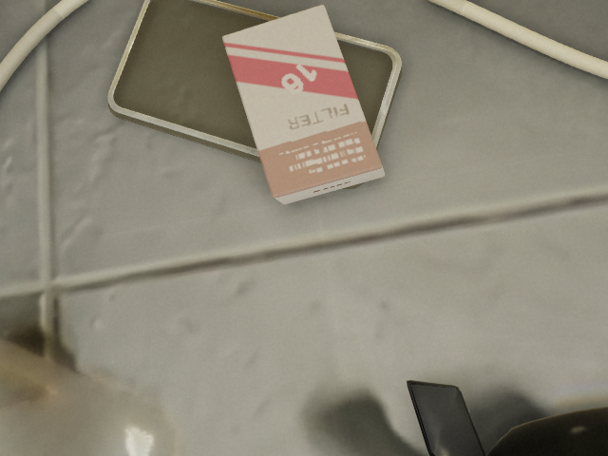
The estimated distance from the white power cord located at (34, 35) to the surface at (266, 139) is 17.5 cm.
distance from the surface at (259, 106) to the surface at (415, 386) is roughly 15.8 cm
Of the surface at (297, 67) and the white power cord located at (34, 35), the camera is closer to the surface at (297, 67).
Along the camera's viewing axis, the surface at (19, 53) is 33.3 cm out.
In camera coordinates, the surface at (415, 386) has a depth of 22.6 cm.
